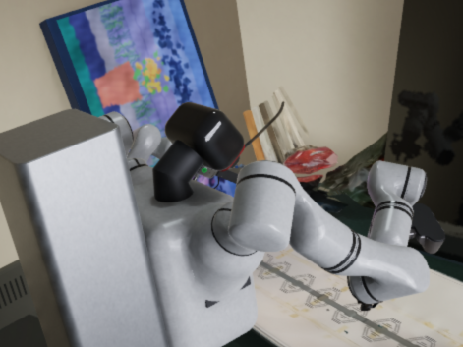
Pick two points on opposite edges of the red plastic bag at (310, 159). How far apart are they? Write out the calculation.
True span ≈ 15.8 cm
Edge pixels: (284, 159), (336, 159)
Apparent span = 336 − 284 = 52 px
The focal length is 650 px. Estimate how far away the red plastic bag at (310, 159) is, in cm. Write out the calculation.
Depth = focal length × true span / apparent span = 650 × 15.8 / 52 = 197.5 cm
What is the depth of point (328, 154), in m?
1.877
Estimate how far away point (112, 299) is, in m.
0.970
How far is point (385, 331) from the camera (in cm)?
132.2
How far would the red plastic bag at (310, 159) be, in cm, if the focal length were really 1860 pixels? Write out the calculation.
Depth = focal length × true span / apparent span = 1860 × 15.8 / 52 = 565.2 cm
